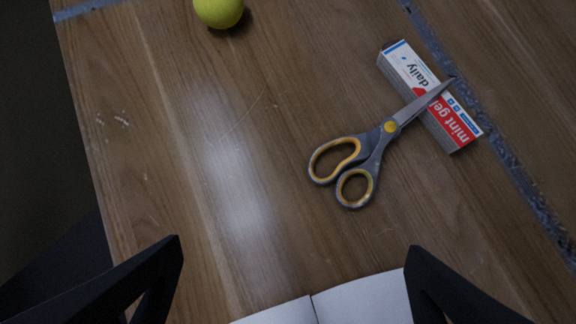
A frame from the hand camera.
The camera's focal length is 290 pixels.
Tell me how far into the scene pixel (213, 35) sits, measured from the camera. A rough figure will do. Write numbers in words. forty centimetres
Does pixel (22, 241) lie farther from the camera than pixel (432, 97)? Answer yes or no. yes
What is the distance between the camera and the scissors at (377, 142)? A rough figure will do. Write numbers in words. thirty-four centimetres
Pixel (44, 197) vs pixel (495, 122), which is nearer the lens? pixel (495, 122)
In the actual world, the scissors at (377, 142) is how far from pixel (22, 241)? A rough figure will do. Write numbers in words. one hundred fifty-one centimetres
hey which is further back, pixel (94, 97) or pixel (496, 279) pixel (94, 97)
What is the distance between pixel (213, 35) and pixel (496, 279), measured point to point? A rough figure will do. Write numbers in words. forty-five centimetres
